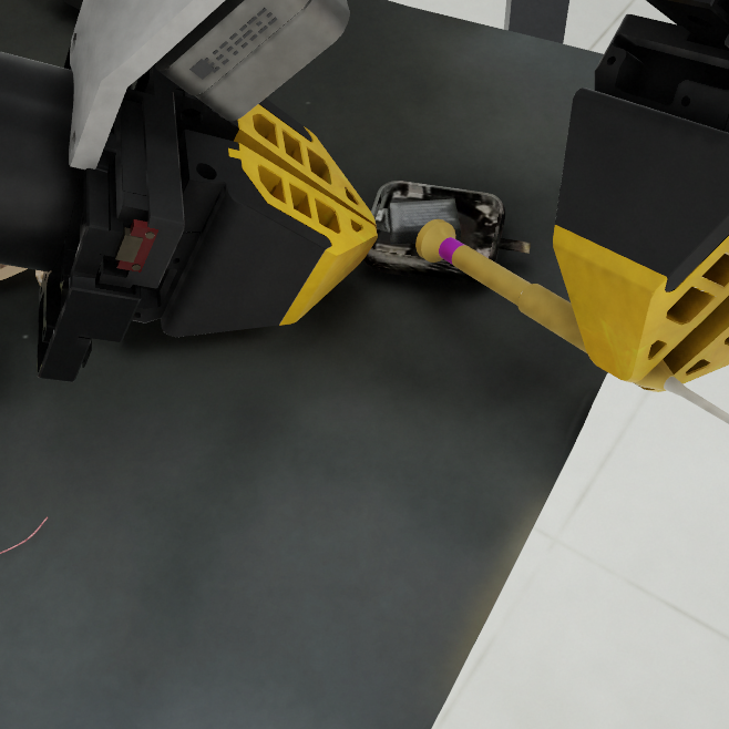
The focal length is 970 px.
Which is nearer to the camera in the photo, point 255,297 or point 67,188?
point 67,188

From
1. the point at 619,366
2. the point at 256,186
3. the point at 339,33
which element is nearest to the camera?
the point at 339,33

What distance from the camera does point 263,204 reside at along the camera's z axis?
0.876 ft

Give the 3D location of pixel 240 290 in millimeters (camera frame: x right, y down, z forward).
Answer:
(-37, -22, 288)

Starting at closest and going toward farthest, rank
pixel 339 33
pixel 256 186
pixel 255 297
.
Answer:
pixel 339 33 → pixel 256 186 → pixel 255 297

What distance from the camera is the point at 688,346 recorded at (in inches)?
9.90

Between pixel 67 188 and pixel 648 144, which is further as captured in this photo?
pixel 67 188

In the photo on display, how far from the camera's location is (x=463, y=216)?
0.344 m

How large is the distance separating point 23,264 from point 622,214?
0.523 ft

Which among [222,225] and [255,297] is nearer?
[222,225]

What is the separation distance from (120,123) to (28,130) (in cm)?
2.3

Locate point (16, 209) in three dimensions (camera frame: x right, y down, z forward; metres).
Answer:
(-0.090, -0.040, 0.250)

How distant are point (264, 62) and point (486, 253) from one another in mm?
131

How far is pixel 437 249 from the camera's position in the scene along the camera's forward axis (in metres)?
0.312

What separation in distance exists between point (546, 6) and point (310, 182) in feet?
1.587

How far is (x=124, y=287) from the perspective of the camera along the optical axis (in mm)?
253

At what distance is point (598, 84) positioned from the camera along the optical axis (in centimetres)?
24.7

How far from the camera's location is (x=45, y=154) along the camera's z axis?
24.8cm

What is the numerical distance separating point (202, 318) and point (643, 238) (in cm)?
13.5

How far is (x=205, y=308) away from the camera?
29.1 centimetres

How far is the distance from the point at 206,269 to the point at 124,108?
0.162ft

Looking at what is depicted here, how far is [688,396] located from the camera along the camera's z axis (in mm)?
242

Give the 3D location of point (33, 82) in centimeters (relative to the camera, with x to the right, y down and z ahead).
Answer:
(-8.6, -7.3, 25.2)
